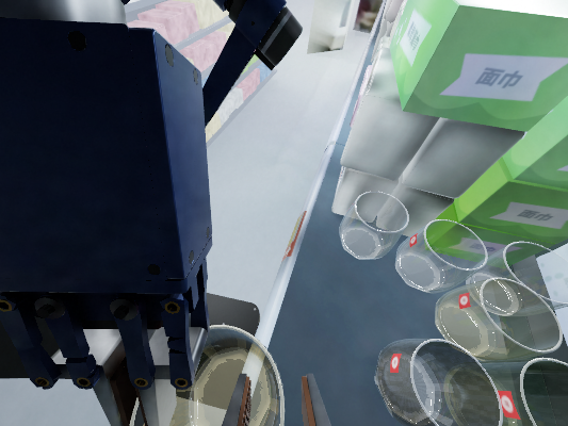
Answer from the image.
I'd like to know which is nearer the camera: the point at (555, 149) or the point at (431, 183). The point at (555, 149).
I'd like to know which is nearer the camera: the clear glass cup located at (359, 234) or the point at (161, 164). The point at (161, 164).
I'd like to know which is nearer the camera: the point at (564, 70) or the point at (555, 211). The point at (564, 70).
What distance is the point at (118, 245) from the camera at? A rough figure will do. 7 cm.
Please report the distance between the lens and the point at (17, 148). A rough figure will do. 6 cm.
